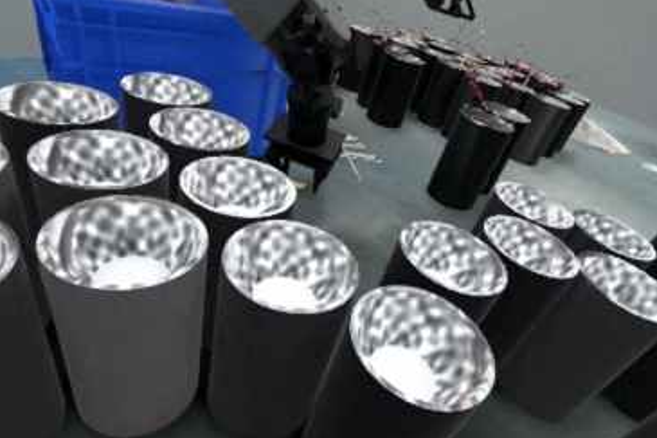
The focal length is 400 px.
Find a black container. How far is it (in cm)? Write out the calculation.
Pixel: (461, 155)
Opposite edges: (449, 206), (490, 113)
Size in pixels = sqrt((490 - 449)^2 + (206 - 113)^2) = 102 px
Physical size ≈ 18.1 cm
Distance from the camera = focal length * physical size / size in pixels = 400 * 18.1 / 102 = 71.0 cm
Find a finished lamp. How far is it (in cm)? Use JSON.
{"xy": [121, 303], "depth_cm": 21.0}
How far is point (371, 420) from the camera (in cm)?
21.6
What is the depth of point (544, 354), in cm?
37.5
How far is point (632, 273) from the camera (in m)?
0.378
